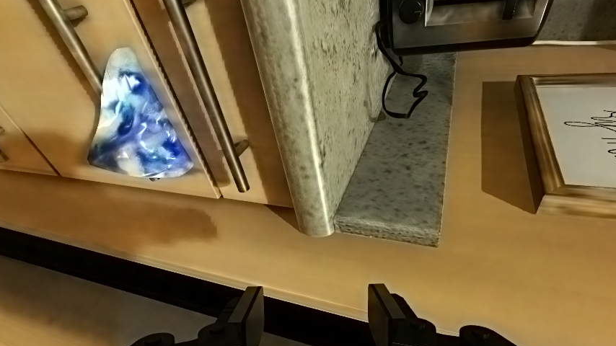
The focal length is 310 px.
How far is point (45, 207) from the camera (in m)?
0.445
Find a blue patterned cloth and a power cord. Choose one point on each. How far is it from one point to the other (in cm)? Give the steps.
Blue patterned cloth: at (131, 128), depth ≈ 30.5 cm
Power cord: at (423, 94), depth ≈ 30.6 cm
Gap in the image plane ≈ 28.8 cm
Depth gap = 30.6 − 30.5 = 0.1 cm
Straight-line distance = √(gap in the image plane² + depth gap²) = √(28.8² + 0.1²) = 28.8 cm
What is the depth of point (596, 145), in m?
0.352
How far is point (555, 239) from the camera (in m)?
0.282
